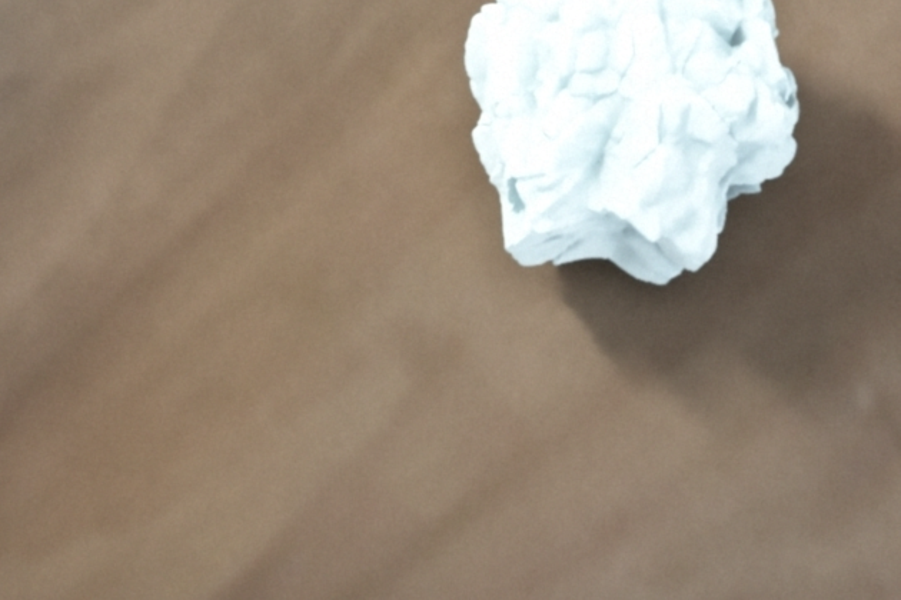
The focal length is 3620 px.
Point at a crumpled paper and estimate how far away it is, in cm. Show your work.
Position in the image: (678, 72)
Endpoints: (482, 116), (794, 84)
Size in the image = sqrt((794 - 482)^2 + (116 - 84)^2) = 314 px
Physical size: about 6.6 cm
Depth = focal length * physical size / size in the image = 3620 * 6.6 / 314 = 76.1 cm
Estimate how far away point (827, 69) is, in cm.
80.3
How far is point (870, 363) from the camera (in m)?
0.79
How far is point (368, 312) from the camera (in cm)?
80.0
